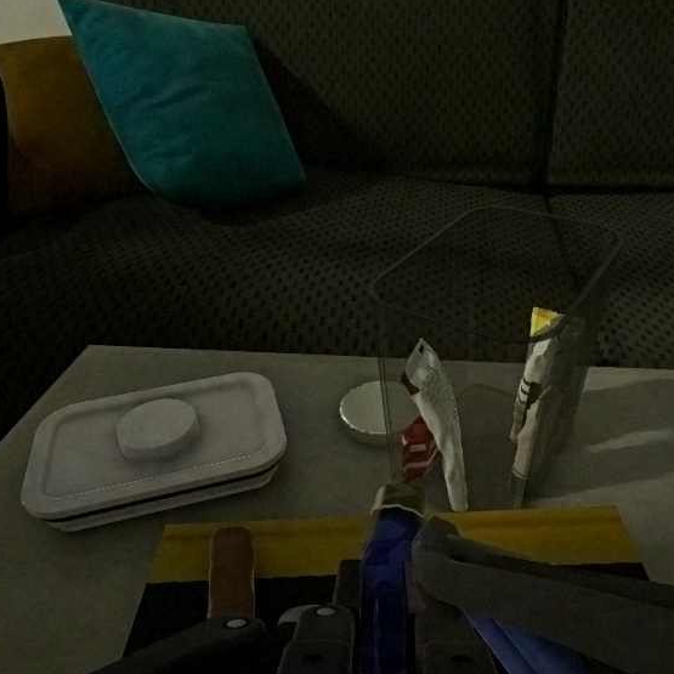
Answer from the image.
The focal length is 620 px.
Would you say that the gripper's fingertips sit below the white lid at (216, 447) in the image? Yes.
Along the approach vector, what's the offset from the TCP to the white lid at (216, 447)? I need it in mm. 228 mm in the pointing direction.
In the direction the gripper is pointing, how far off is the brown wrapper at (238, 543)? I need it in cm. About 11 cm, forward only.
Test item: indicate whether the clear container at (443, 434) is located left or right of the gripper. Right for the clear container at (443, 434).
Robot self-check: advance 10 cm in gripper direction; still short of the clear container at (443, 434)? yes
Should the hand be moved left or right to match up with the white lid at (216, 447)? It's left for the white lid at (216, 447).
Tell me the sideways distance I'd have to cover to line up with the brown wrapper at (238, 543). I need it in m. 0.07 m to the left or so.
